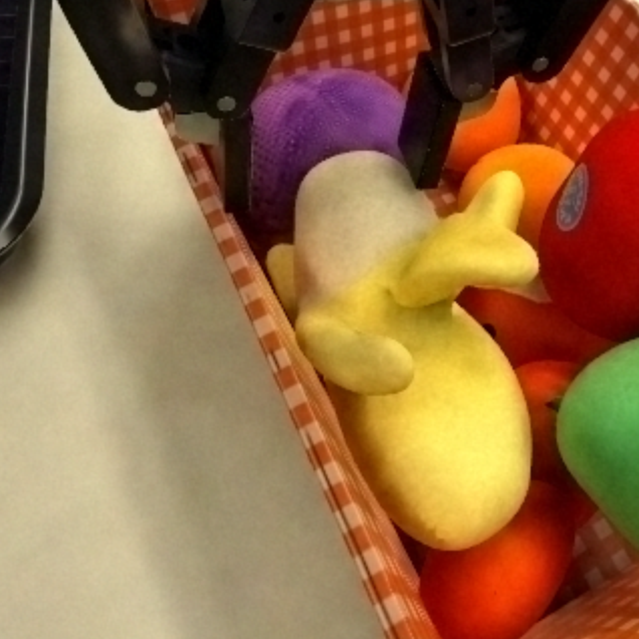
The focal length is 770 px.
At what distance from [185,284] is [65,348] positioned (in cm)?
5.0

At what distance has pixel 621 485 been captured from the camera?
0.182 metres

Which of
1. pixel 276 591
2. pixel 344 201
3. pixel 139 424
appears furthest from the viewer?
pixel 139 424

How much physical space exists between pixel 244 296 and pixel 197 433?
0.102 metres

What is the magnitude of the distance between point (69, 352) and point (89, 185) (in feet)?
0.268

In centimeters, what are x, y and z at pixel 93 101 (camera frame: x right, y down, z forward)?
(-10.7, -10.6, 37.8)

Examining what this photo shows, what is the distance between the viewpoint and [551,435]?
0.752 feet

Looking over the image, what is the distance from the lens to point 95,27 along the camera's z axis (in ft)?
0.516

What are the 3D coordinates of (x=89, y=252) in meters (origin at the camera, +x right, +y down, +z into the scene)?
(-0.094, -0.030, 0.336)

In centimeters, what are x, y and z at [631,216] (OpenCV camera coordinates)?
(8.5, -2.8, 20.0)

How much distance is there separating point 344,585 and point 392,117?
16.5cm

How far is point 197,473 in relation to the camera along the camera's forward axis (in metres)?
0.289

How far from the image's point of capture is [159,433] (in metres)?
0.297

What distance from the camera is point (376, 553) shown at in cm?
17.6

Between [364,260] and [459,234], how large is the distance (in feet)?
0.114

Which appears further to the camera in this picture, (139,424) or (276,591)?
(139,424)

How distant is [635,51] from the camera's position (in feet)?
0.873

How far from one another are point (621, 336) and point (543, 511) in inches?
2.17

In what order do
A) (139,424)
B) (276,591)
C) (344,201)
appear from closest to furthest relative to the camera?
(344,201) → (276,591) → (139,424)

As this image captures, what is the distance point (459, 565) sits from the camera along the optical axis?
0.734ft

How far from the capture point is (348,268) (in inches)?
8.86

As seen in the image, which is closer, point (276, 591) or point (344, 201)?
point (344, 201)
